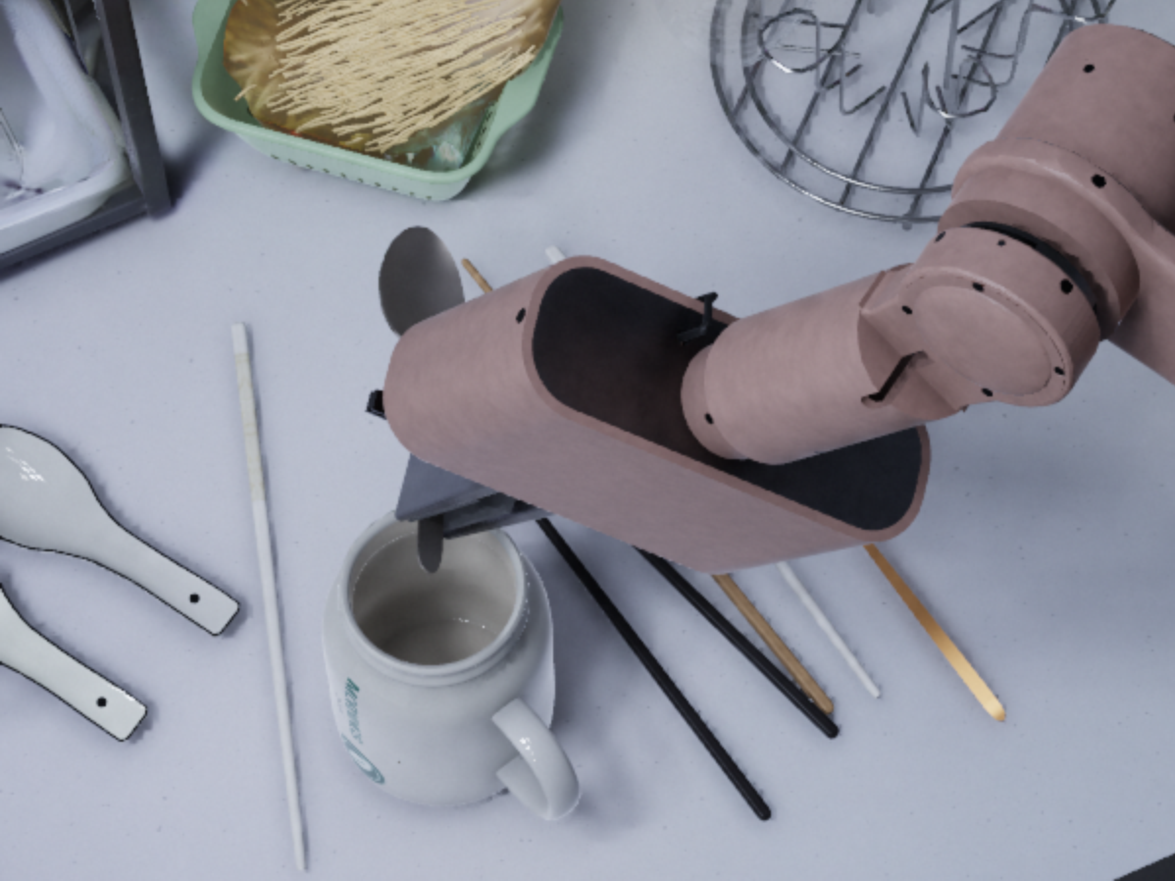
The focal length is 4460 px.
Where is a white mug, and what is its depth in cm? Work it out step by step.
Pixel: (444, 660)
Edge pixels: (329, 689), (552, 651)
Apparent size = sqrt((552 - 329)**2 + (689 - 651)**2) = 226 px
Physical size ~ 8.1 cm
Distance = focal length * physical size / apparent size = 4460 * 8.1 / 226 = 159.8 cm
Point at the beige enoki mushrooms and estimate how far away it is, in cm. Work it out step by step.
Pixel: (410, 85)
Edge pixels: (241, 89), (543, 45)
Apparent size = sqrt((543 - 241)**2 + (89 - 45)**2) = 305 px
Physical size ~ 12.0 cm
Distance = focal length * physical size / apparent size = 4460 * 12.0 / 305 = 175.5 cm
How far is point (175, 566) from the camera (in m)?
1.67
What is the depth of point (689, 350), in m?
1.38
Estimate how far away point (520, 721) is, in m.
1.57
